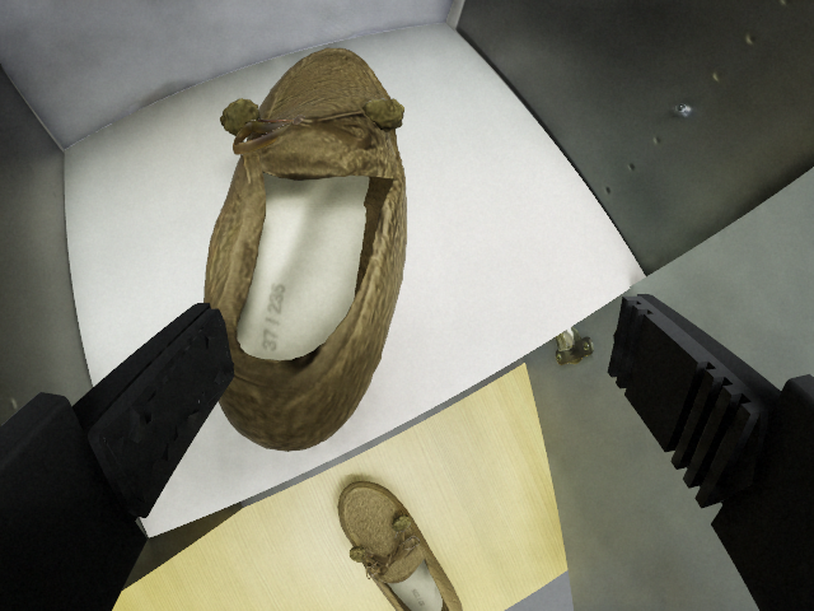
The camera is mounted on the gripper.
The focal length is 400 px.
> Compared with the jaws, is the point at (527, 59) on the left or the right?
right
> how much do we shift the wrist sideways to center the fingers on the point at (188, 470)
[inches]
left by 5 inches
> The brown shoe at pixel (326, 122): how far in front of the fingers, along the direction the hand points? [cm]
~12 centimetres
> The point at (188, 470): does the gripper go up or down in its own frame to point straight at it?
down
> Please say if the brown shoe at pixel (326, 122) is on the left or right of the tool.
left
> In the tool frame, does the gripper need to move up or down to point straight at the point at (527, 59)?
up
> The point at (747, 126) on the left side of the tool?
no
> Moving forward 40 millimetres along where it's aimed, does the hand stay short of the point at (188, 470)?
yes
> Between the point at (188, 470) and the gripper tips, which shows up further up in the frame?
the gripper tips
